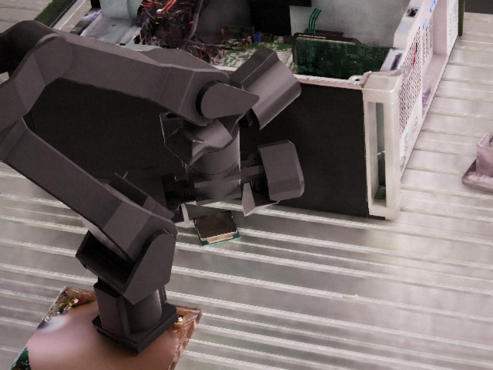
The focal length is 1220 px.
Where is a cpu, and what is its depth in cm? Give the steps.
Pixel: (209, 233)
Edges: (197, 232), (235, 223)
Apparent span = sqrt((235 - 197)^2 + (232 - 223)^2) = 39 px
Actual span ≈ 4.5 cm
Depth = focal length * actual span / apparent span = 1220 * 4.5 / 39 = 140.8 cm
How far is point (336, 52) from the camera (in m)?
1.520
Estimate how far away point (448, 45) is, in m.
1.611
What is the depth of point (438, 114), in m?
1.546
